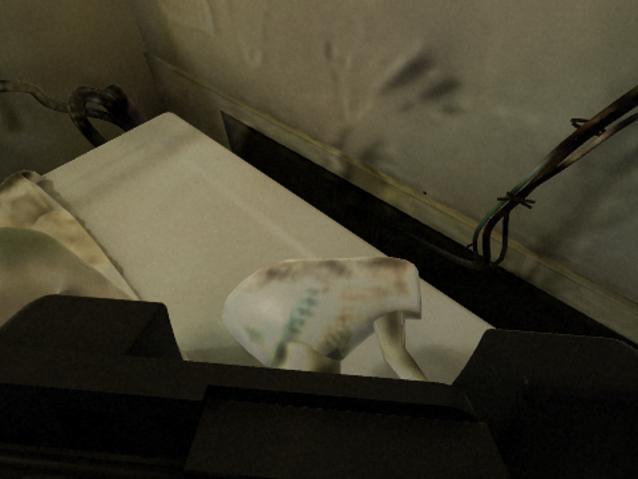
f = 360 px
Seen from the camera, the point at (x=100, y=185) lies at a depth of 38 centimetres.
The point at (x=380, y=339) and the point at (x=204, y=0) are 51 centimetres apart.
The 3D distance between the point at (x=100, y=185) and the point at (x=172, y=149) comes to 9 centimetres.
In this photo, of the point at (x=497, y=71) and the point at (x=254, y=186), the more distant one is the point at (x=254, y=186).
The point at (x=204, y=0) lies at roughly 46 centimetres from the camera.
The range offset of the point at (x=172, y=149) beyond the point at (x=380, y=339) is 28 centimetres.
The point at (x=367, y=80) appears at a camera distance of 35 centimetres.
